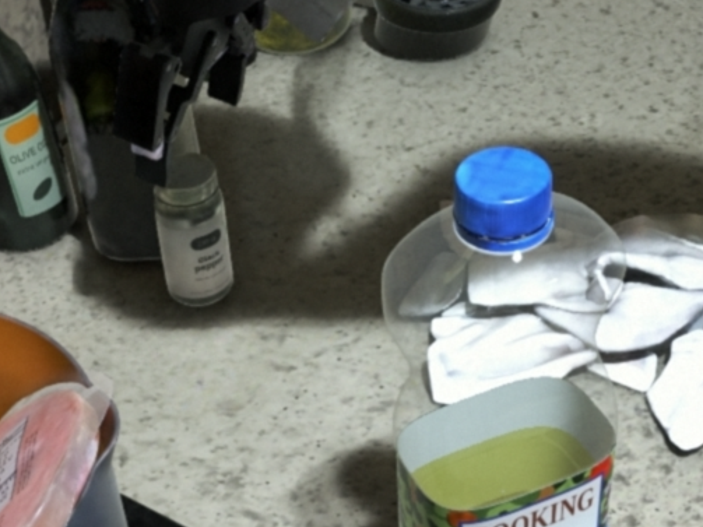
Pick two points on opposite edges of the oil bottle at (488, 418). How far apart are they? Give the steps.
Physical size: about 10.6 cm
Opposite edges: (393, 425), (617, 410)
Size in the image = sqrt((617 - 393)^2 + (425 - 410)^2) = 225 px
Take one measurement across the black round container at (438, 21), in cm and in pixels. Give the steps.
Physical size: about 9.6 cm
Opposite edges: (374, 3), (499, 3)
Size in the image = 499 - 374 = 125 px
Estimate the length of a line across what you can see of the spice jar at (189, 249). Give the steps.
Physical size: about 4.5 cm
Opposite edges: (162, 254), (228, 244)
Size in the image = sqrt((228 - 162)^2 + (254 - 244)^2) = 67 px
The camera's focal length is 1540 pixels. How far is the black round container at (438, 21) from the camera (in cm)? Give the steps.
Depth = focal length * physical size / size in the image = 1540 * 9.6 / 125 = 118.3 cm
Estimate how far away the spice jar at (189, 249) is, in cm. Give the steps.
Depth = focal length * physical size / size in the image = 1540 * 4.5 / 67 = 103.4 cm
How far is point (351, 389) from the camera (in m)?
0.967
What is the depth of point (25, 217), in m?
1.093
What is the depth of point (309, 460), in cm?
92.7
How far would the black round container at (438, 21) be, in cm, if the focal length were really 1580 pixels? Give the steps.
Depth = focal length * physical size / size in the image = 1580 * 9.6 / 125 = 121.3 cm
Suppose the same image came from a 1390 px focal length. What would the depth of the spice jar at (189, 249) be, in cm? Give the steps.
Depth = focal length * physical size / size in the image = 1390 * 4.5 / 67 = 93.4 cm
